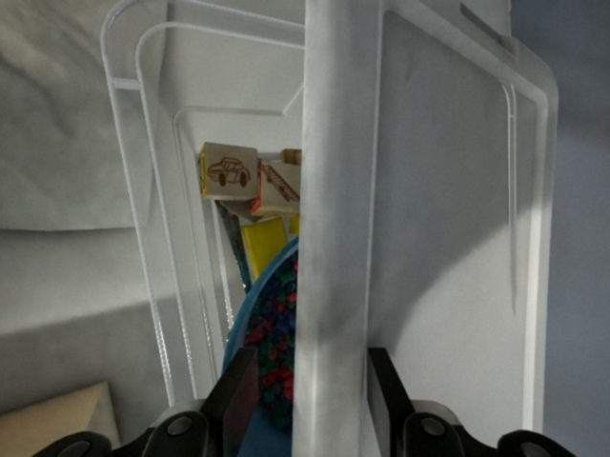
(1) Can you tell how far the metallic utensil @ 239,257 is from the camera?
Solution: ~18.9 centimeters.
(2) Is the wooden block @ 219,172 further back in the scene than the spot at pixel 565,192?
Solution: No.
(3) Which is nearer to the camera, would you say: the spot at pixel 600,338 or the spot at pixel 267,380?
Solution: The spot at pixel 267,380.
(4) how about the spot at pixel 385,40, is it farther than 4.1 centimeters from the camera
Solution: Yes.
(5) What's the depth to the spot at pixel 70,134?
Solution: ~15.5 centimeters.
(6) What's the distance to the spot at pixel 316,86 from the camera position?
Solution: ~8.6 centimeters.
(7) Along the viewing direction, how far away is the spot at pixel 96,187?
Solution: ~16.0 centimeters.
